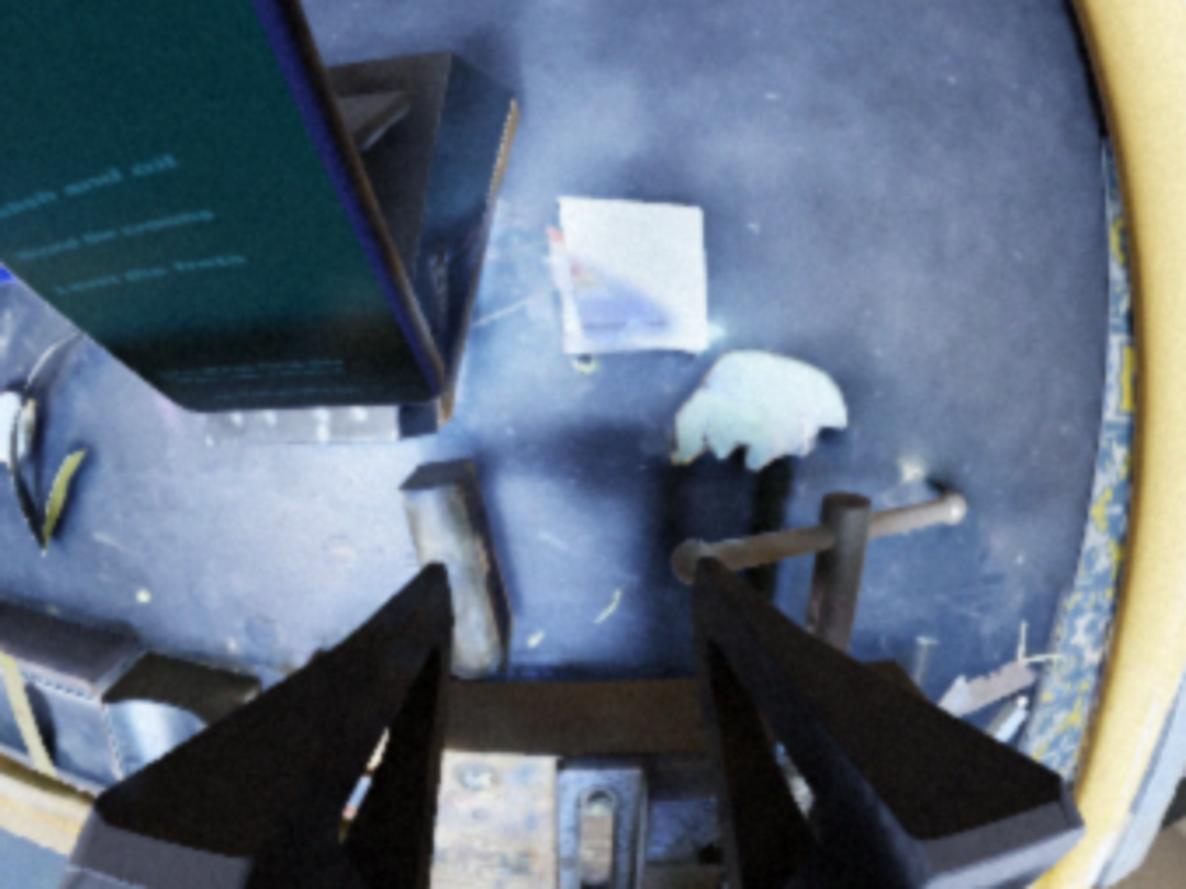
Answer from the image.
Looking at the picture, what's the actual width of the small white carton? My estimate is 3.9 centimeters.
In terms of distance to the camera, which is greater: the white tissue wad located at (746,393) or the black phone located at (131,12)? It would be the white tissue wad.
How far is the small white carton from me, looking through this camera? Around 18.3 centimeters.
